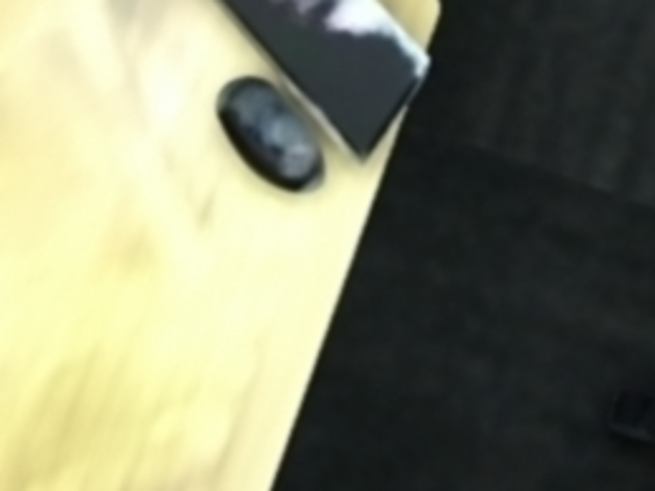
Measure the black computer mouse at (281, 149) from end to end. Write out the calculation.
Physical size ~ 10.5 cm
Opposite edges: (225, 86), (316, 189)
Apparent size = sqrt((316 - 225)**2 + (189 - 86)**2) = 137 px
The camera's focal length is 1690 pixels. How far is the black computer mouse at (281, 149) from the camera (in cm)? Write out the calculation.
Distance = focal length * physical size / apparent size = 1690 * 10.5 / 137 = 129.5 cm
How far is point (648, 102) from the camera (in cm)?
212.0
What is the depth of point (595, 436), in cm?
199.5
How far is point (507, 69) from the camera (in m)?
2.12
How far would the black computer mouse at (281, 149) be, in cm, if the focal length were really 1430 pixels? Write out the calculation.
Distance = focal length * physical size / apparent size = 1430 * 10.5 / 137 = 109.6 cm
